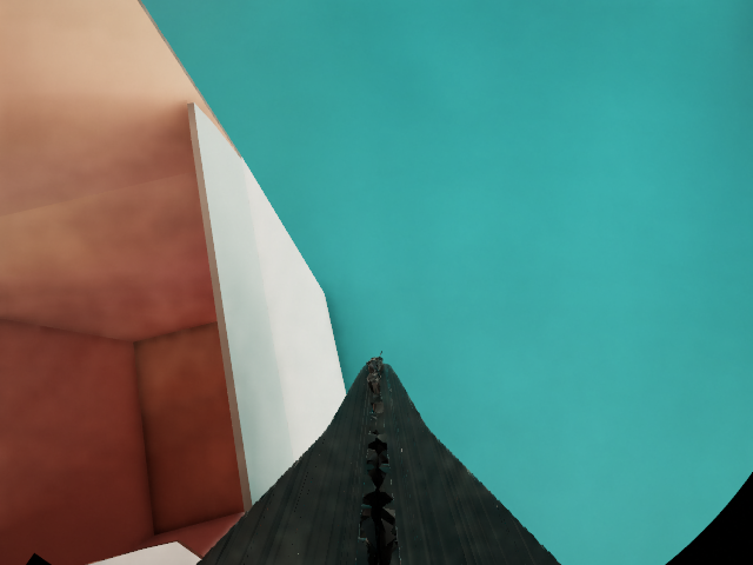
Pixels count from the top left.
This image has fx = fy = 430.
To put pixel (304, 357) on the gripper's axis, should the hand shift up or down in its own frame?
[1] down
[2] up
[1] down
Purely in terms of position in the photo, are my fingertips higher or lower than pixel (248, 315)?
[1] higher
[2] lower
[2] lower
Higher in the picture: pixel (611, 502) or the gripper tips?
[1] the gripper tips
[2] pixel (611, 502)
[1] the gripper tips
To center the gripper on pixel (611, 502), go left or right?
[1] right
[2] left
[1] right
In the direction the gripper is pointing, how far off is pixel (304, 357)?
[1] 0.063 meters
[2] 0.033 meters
[1] 0.063 meters
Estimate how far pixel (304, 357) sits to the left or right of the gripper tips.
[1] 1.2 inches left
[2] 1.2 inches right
[1] 1.2 inches left
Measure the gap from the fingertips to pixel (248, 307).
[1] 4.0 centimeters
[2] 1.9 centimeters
[1] 4.0 centimeters
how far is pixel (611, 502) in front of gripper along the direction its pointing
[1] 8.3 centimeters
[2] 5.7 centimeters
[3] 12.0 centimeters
[3] 12.0 centimeters
